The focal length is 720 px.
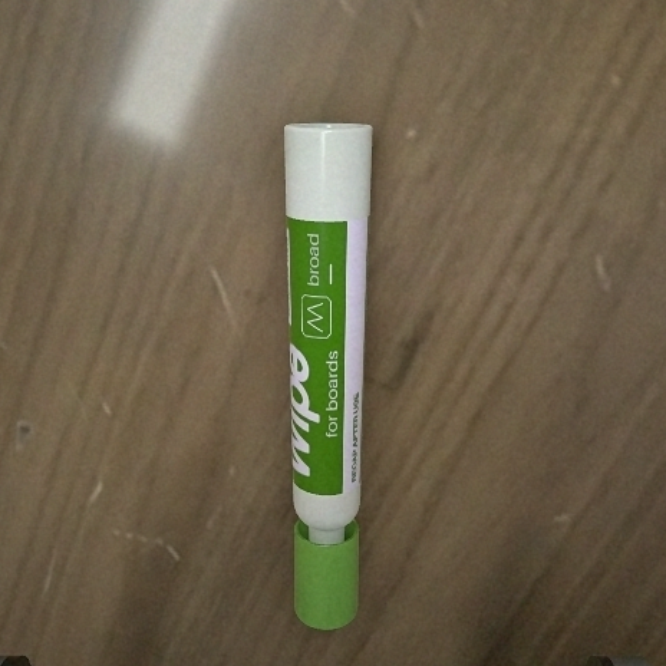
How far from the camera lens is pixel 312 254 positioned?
14.8 cm

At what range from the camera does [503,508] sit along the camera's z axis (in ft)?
0.618

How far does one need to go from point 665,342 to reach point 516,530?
0.061 m

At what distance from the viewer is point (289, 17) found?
0.150m

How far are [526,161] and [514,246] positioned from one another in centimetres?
1.9

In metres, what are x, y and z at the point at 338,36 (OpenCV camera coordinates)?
(0.001, -0.062, 0.151)

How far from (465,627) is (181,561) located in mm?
81

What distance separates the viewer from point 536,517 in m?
0.189

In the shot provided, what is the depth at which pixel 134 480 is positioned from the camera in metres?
0.185

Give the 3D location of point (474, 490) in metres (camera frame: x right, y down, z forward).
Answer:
(0.037, 0.041, 0.186)

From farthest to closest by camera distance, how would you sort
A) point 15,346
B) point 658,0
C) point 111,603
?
point 111,603
point 15,346
point 658,0

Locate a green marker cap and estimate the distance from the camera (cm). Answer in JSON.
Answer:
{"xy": [323, 584], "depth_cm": 17.5}

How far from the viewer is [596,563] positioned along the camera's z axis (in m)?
0.194

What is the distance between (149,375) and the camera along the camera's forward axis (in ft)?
0.576

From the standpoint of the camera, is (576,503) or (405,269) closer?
(405,269)

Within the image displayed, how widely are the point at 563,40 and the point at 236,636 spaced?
0.564 ft

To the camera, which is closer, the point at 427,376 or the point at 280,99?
the point at 280,99

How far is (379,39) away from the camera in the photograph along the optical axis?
5.96 inches
